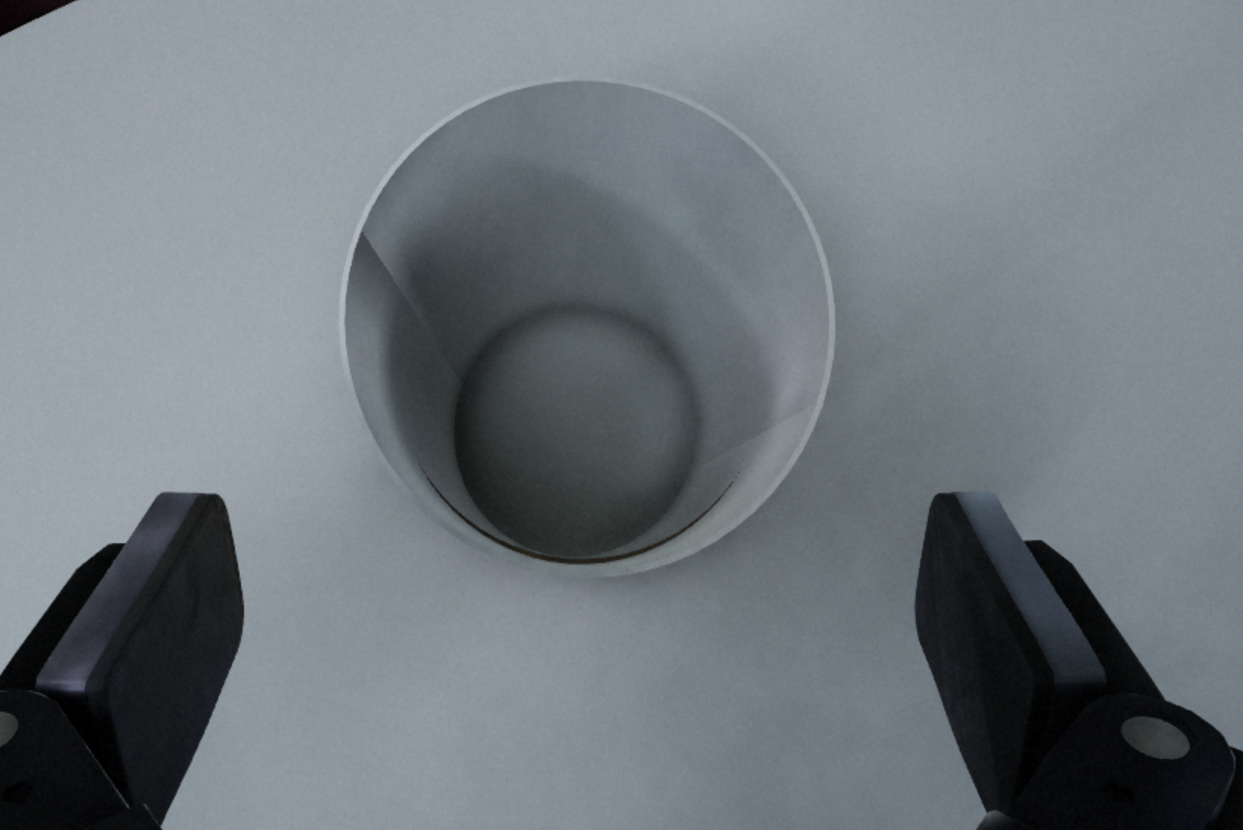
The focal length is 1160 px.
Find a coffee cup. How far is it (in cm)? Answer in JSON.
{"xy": [644, 260], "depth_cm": 23.2}
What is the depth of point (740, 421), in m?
0.218
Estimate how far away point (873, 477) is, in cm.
25.8
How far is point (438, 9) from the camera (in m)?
0.279
